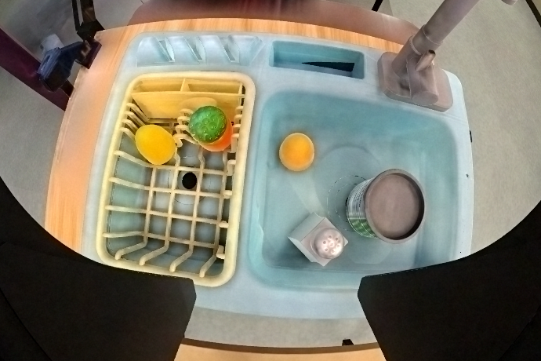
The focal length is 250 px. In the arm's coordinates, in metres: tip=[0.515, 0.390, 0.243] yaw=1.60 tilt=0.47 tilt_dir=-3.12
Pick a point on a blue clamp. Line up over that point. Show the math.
Blue clamp: at (52, 69)
Spot straight below the gripper: (271, 248)
Error right in the image ≈ -0.310 m
Error up in the image ≈ 0.227 m
Image right, in the arm's axes = (cos(yaw), sin(yaw)) = (cos(1.60), sin(1.60)) = (-0.029, 1.000)
Image up, in the arm's axes = (-sin(yaw), cos(yaw)) = (-1.000, -0.029)
Move = error right * image right + error up * image up = -0.310 * (-0.029, 1.000) + 0.227 * (-1.000, -0.029) = (-0.218, -0.317) m
Goal = tip + move = (0.515, 0.390) + (-0.218, -0.317) = (0.297, 0.073) m
Length of the move = sqrt((-0.218)^2 + (-0.317)^2) = 0.385 m
Lined up to begin with (within 0.02 m)? 0.385 >= 0.02, so no
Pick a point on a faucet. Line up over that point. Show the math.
Faucet: at (417, 64)
Spot straight below the gripper: (271, 248)
Error right in the image ≈ 0.118 m
Error up in the image ≈ 0.151 m
Image right, in the arm's axes = (cos(yaw), sin(yaw)) = (cos(1.60), sin(1.60)) = (-0.029, 1.000)
Image up, in the arm's axes = (-sin(yaw), cos(yaw)) = (-1.000, -0.029)
Move = error right * image right + error up * image up = 0.118 * (-0.029, 1.000) + 0.151 * (-1.000, -0.029) = (-0.154, 0.114) m
Goal = tip + move = (0.515, 0.390) + (-0.154, 0.114) = (0.361, 0.504) m
Length of the move = sqrt((-0.154)^2 + 0.114^2) = 0.192 m
Lined up to begin with (within 0.02 m)? 0.192 >= 0.02, so no
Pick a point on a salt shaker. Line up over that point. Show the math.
Salt shaker: at (310, 235)
Spot straight below the gripper: (271, 248)
Error right in the image ≈ 0.032 m
Error up in the image ≈ 0.017 m
Image right, in the arm's axes = (cos(yaw), sin(yaw)) = (cos(1.60), sin(1.60)) = (-0.029, 1.000)
Image up, in the arm's axes = (-sin(yaw), cos(yaw)) = (-1.000, -0.029)
Move = error right * image right + error up * image up = 0.032 * (-0.029, 1.000) + 0.017 * (-1.000, -0.029) = (-0.018, 0.032) m
Goal = tip + move = (0.515, 0.390) + (-0.018, 0.032) = (0.497, 0.422) m
Length of the move = sqrt((-0.018)^2 + 0.032^2) = 0.037 m
Lined up to begin with (within 0.02 m)? 0.037 >= 0.02, so no
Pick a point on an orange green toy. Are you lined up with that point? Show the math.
Orange green toy: at (204, 125)
Spot straight below the gripper: (271, 248)
Error right in the image ≈ -0.055 m
Error up in the image ≈ 0.106 m
Image right, in the arm's axes = (cos(yaw), sin(yaw)) = (cos(1.60), sin(1.60)) = (-0.029, 1.000)
Image up, in the arm's axes = (-sin(yaw), cos(yaw)) = (-1.000, -0.029)
Move = error right * image right + error up * image up = -0.055 * (-0.029, 1.000) + 0.106 * (-1.000, -0.029) = (-0.104, -0.058) m
Goal = tip + move = (0.515, 0.390) + (-0.104, -0.058) = (0.411, 0.332) m
Length of the move = sqrt((-0.104)^2 + (-0.058)^2) = 0.119 m
Lined up (within 0.02 m)? 0.119 >= 0.02, so no
